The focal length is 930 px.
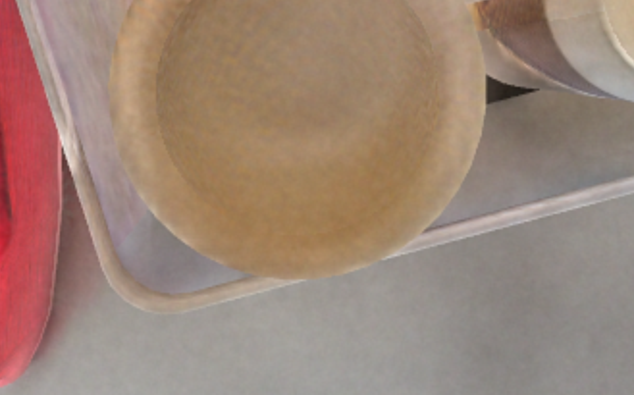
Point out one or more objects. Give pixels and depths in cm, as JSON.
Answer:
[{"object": "bottle", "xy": [303, 160], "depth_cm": 15.3}]

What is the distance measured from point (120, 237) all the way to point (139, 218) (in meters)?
0.020

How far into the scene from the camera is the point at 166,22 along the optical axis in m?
0.149

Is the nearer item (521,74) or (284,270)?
(284,270)

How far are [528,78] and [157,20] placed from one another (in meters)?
0.146

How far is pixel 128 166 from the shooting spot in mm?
154

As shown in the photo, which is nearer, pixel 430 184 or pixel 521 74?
pixel 430 184

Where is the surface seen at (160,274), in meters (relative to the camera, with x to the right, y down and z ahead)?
(-0.037, 0.018, 0.220)

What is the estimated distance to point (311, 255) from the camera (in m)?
0.157

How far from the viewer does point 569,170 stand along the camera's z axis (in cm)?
22.9

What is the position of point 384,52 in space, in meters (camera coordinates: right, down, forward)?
(0.011, -0.024, 0.152)

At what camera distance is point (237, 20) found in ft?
0.490

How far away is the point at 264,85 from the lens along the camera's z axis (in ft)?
0.496

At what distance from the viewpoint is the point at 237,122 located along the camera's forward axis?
0.152 meters

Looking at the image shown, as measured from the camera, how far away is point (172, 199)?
0.154 meters

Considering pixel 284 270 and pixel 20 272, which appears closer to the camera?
pixel 284 270

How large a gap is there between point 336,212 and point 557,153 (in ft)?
0.354

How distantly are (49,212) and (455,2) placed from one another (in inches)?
7.45
